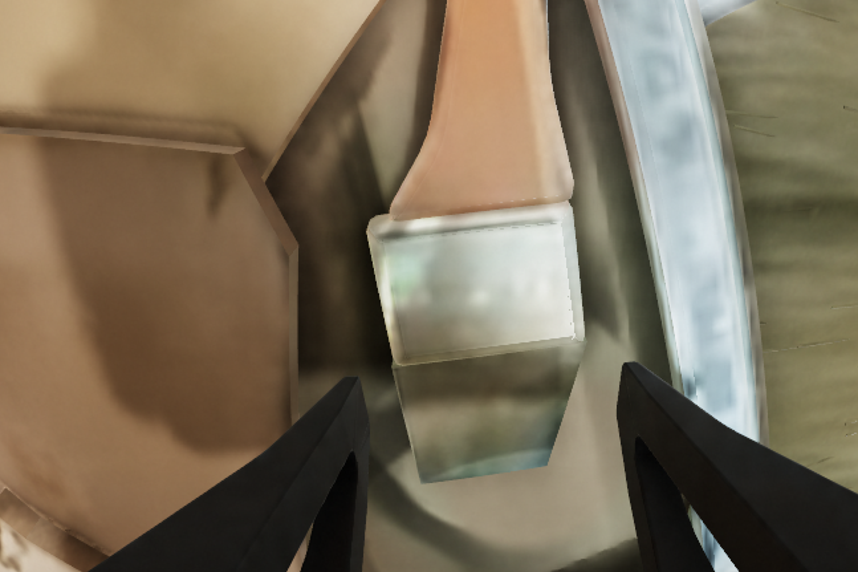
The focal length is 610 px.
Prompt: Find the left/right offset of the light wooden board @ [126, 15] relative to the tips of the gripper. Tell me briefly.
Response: Looks like 7.1 centimetres to the left.

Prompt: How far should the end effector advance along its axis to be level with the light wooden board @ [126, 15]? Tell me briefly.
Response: Estimated 2.6 centimetres.

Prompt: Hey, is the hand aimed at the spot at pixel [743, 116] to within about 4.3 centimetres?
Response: No

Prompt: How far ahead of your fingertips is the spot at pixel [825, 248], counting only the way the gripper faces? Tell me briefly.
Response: 1.2 centimetres ahead.

